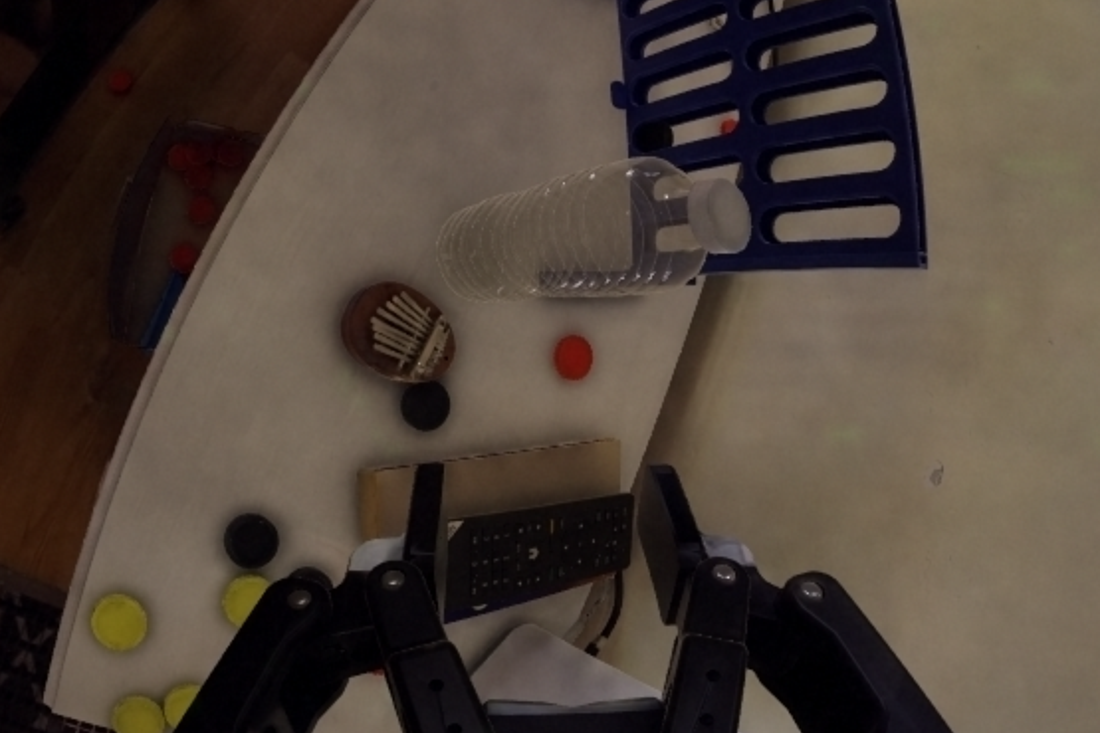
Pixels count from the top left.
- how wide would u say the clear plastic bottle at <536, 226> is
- approx. 2.3 in
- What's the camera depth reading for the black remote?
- approx. 15.7 in
